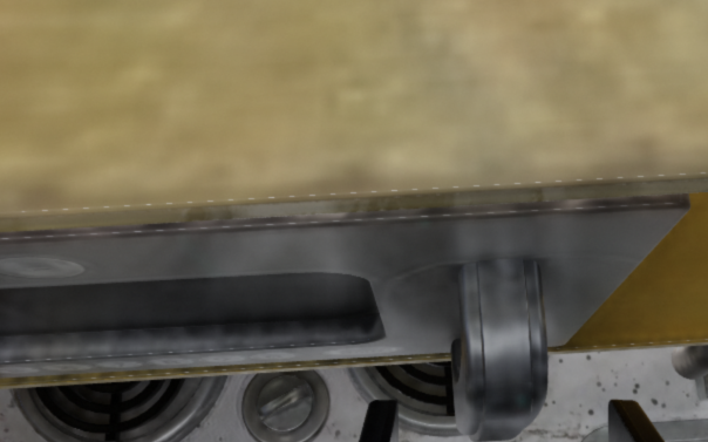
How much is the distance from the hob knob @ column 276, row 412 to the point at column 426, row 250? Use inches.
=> around 14.9 inches
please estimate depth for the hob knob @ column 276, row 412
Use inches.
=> around 20.6 inches
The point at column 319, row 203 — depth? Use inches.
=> around 5.4 inches
